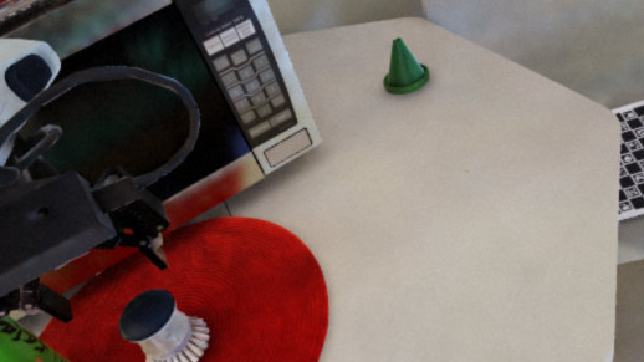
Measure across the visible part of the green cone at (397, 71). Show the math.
Actual span ≈ 6.0 cm
Opposite edges: (383, 85), (414, 57)
Apparent span = √((414 − 383)² + (85 − 57)²) = 42 px
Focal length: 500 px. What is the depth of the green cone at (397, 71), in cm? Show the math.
Distance from the camera = focal length × actual span ÷ apparent span = 500 × 6.0 ÷ 42 = 71.4 cm
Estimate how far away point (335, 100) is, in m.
0.793
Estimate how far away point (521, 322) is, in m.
0.429
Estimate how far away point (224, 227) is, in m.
0.652
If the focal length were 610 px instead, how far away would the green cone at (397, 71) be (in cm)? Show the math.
Distance from the camera = focal length × actual span ÷ apparent span = 610 × 6.0 ÷ 42 = 87.1 cm
